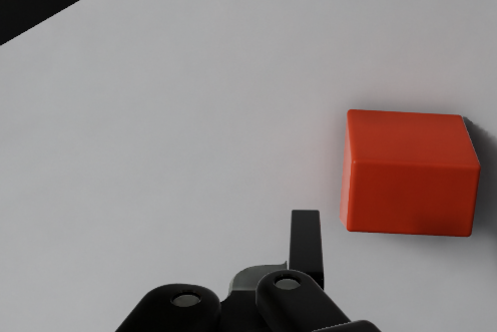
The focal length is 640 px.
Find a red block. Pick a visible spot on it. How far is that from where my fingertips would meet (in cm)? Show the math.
Where the fingertips would meet: pixel (422, 243), depth ~ 17.2 cm
Red block: pixel (416, 178), depth ~ 19.6 cm
Forward = object depth - fingertip depth = 19.6 - 17.2 = 2.4 cm
Right of the fingertips ~ 0.2 cm
Down from the fingertips ~ -1.8 cm
Straight-line distance = sqrt(forward**2 + right**2 + down**2) = sqrt(2.4**2 + 0.2**2 + (-1.8)**2) = 3.0 cm
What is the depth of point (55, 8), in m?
1.234
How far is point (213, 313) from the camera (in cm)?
11.3
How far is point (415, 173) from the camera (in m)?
0.195
